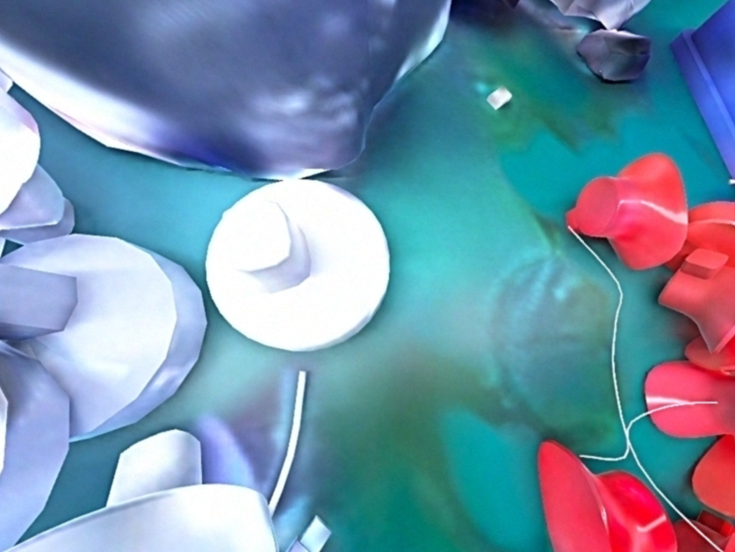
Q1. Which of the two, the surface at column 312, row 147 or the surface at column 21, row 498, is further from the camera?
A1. the surface at column 312, row 147

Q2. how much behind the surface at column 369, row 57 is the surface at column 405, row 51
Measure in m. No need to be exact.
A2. roughly 0.03 meters

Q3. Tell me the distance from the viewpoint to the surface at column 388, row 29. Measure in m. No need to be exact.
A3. roughly 0.17 meters

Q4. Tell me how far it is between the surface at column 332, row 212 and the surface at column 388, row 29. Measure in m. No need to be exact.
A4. roughly 0.13 meters

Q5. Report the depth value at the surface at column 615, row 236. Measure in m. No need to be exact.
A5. roughly 0.17 meters

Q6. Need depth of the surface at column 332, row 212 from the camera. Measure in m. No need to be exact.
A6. roughly 0.16 meters

